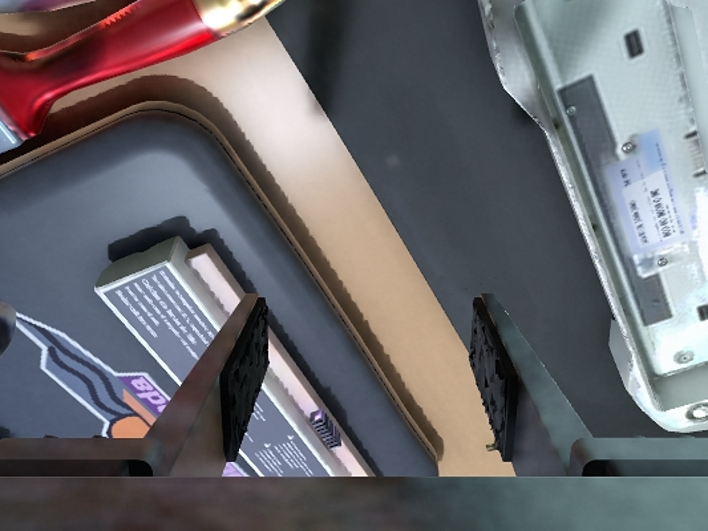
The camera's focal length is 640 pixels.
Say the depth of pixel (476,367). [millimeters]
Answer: around 183 mm
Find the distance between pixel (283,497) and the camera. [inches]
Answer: around 3.3 in
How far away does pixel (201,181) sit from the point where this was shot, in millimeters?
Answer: around 236 mm
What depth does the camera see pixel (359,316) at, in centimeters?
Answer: around 30.7 cm
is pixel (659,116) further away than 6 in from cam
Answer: yes
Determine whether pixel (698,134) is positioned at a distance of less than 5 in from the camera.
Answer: no
